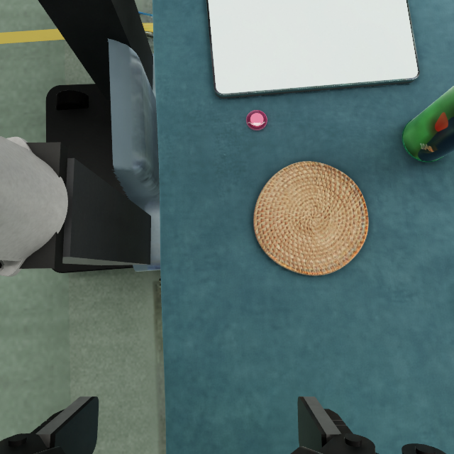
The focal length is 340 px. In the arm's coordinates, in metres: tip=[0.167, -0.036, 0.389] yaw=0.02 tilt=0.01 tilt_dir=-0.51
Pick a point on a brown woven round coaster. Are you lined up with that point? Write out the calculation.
Brown woven round coaster: at (330, 231)
Going straight down, the gripper lands at: (216, 319)
Offset right in the image ≈ 0.155 m
Offset up in the image ≈ 0.116 m
Image right, in the arm's axes = (cos(yaw), sin(yaw)) = (cos(0.02), sin(0.02)) = (1.000, 0.020)
Image up, in the arm's axes = (-sin(yaw), cos(yaw)) = (-0.020, 1.000)
Move = offset right × image right + offset up × image up = 0.155 × (1.000, 0.020) + 0.116 × (-0.020, 1.000) = (0.153, 0.119) m
New position = tip + move = (0.167, -0.036) + (0.153, 0.119) = (0.320, 0.083) m
Distance to move = √(0.153² + 0.119²) = 0.194 m
Lined up (within 0.02 m)? 0.194 ≥ 0.02, so no
